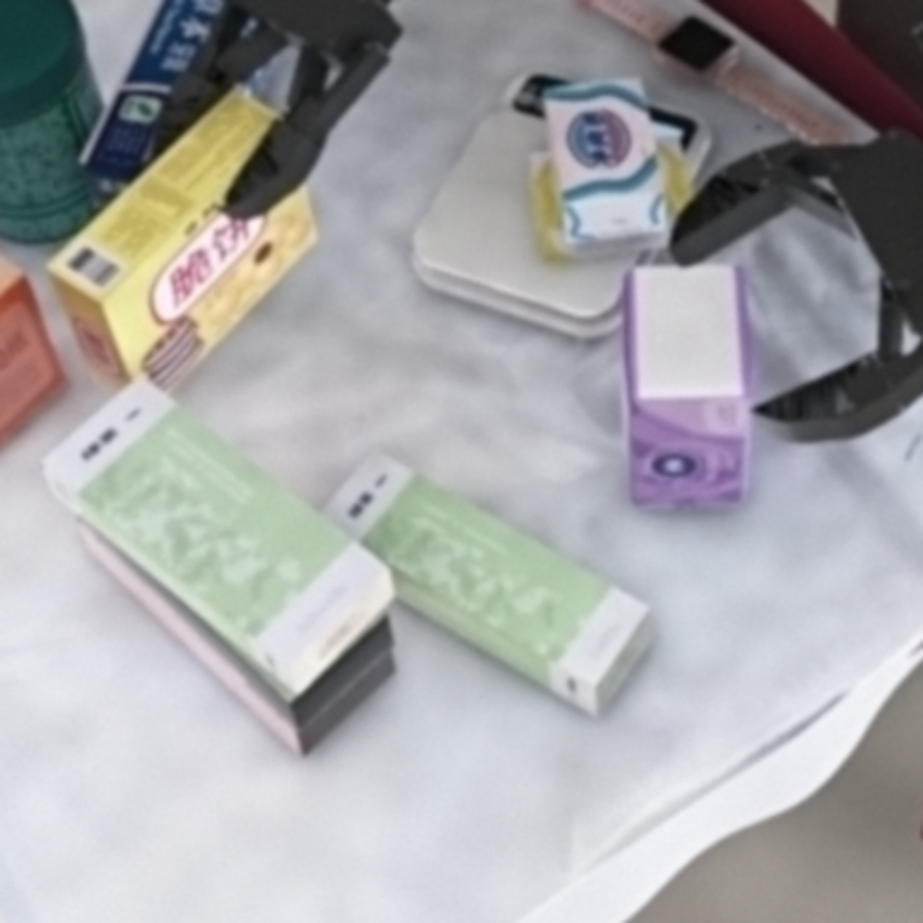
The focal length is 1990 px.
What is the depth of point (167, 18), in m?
1.279
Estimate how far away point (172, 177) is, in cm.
110.6
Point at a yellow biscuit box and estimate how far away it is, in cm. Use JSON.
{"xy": [128, 316], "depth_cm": 108.3}
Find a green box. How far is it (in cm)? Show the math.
Pixel: (234, 572)
Opposite edges: (168, 587), (264, 471)
Apparent size = √((264 - 168)² + (587 - 471)²) = 151 px
True size ≈ 7.6 cm
Depth = focal length · true size / apparent size = 1990 · 7.6 / 151 = 100.2 cm
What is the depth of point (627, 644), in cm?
106.2
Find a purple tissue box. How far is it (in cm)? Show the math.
Pixel: (668, 456)
Opposite edges: (621, 384), (753, 384)
Apparent size = 753 - 621 = 132 px
True size ≈ 7.1 cm
Depth = focal length · true size / apparent size = 1990 · 7.1 / 132 = 107.0 cm
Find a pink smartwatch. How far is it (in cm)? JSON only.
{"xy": [690, 51], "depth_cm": 135.3}
